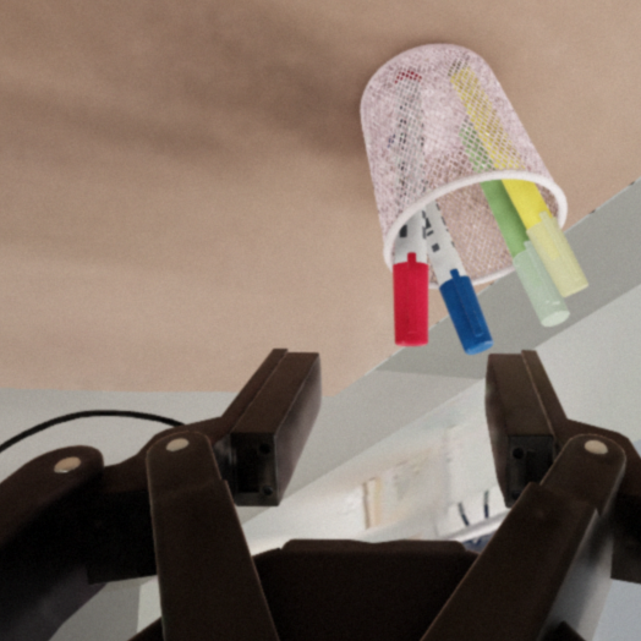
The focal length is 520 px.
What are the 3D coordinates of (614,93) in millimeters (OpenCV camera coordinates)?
(181, -140, 275)

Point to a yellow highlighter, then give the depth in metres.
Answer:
(546,226), 0.221 metres

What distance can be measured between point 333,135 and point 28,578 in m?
0.241

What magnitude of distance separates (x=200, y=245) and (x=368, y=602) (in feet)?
1.031

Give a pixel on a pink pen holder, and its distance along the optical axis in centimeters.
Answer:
[423, 55], 24.3 centimeters

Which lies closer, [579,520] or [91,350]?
[579,520]

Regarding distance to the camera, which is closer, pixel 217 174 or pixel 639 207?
pixel 217 174

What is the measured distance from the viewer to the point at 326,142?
0.295m

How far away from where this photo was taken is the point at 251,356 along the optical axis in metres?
0.531

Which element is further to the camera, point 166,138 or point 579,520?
point 166,138

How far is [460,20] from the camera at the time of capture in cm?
22.8

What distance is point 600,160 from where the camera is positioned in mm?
329

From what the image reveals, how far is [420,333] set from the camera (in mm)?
226

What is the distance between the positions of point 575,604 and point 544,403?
2.20 inches

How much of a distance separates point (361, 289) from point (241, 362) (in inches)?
6.08

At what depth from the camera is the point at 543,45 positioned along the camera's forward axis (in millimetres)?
243

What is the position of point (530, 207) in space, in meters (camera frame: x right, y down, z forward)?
(0.099, -0.054, 0.227)

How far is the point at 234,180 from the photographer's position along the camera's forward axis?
317mm

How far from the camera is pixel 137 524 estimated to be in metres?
0.118
